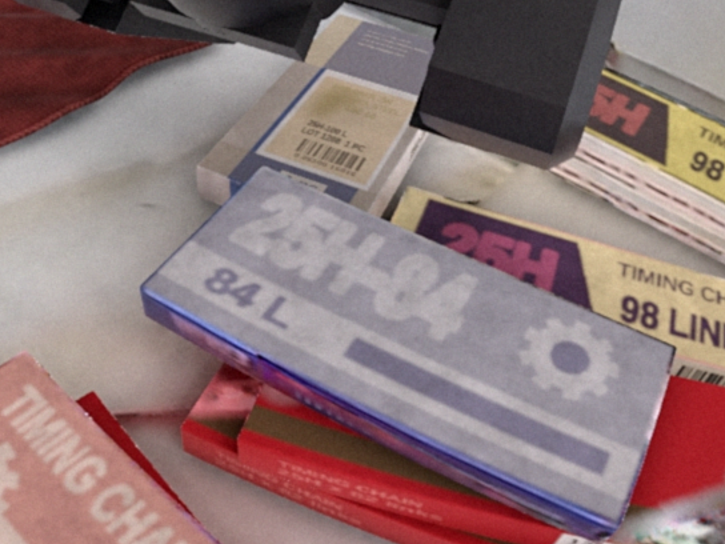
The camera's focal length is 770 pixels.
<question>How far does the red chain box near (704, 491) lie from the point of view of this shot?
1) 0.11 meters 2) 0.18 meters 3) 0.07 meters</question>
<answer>2) 0.18 meters</answer>
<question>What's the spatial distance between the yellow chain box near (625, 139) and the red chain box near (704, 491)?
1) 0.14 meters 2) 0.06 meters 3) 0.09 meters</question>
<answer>1) 0.14 meters</answer>
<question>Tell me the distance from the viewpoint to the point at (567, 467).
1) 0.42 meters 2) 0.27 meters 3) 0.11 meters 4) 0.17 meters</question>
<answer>4) 0.17 meters</answer>
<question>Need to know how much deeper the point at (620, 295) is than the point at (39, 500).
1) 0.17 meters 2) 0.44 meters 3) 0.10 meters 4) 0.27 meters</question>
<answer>3) 0.10 meters</answer>
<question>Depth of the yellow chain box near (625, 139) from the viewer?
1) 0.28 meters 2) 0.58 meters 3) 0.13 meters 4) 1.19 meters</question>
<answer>1) 0.28 meters</answer>
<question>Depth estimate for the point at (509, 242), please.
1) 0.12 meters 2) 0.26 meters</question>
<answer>2) 0.26 meters</answer>
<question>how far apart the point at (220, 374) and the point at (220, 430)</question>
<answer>0.02 meters</answer>
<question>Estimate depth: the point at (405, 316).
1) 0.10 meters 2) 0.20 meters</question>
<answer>2) 0.20 meters</answer>
